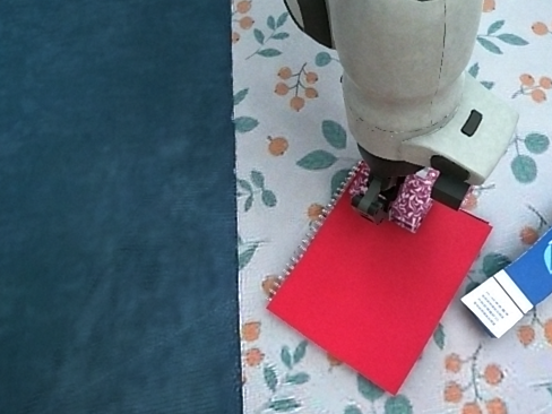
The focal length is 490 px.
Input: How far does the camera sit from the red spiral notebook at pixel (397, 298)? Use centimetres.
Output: 51.3
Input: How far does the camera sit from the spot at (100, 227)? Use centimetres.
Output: 61.4
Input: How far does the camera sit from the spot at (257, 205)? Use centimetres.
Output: 59.1
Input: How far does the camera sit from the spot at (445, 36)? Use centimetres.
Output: 24.6
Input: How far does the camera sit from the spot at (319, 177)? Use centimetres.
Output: 59.2
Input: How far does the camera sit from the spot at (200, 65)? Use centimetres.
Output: 67.0
